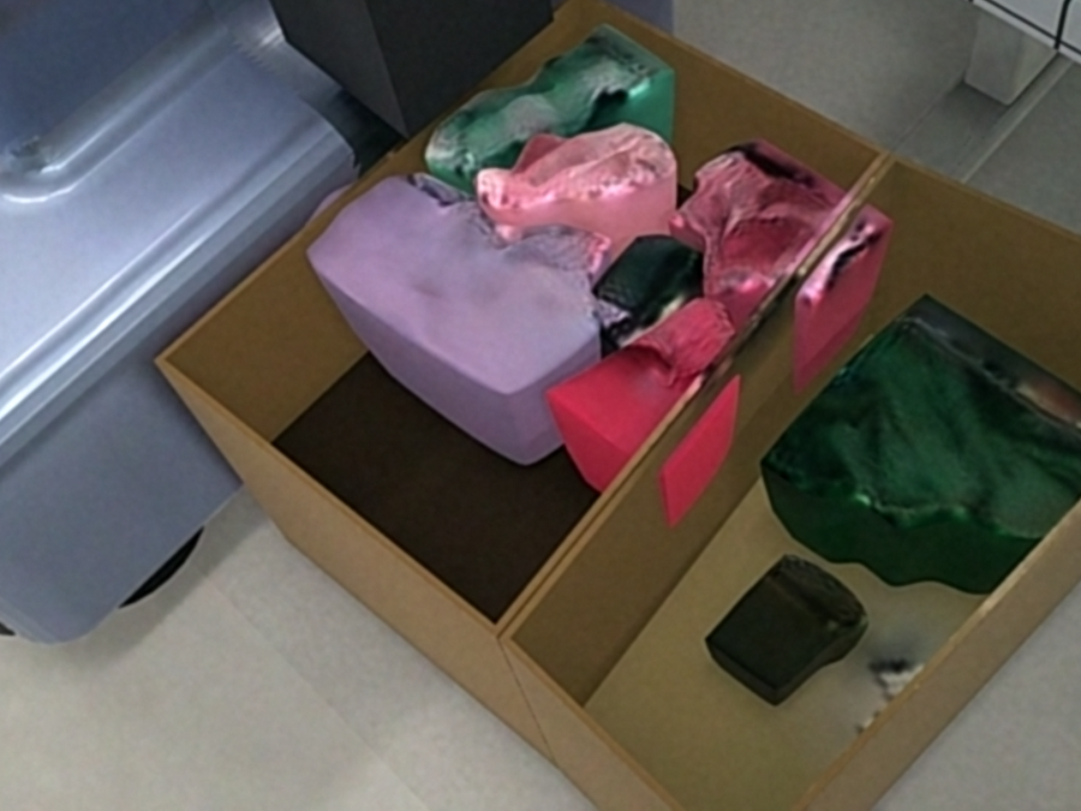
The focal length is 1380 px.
Measured side to side, is the dark pouch larger than 6 cm? Write 1 for yes and 0 for no.
Answer:
1
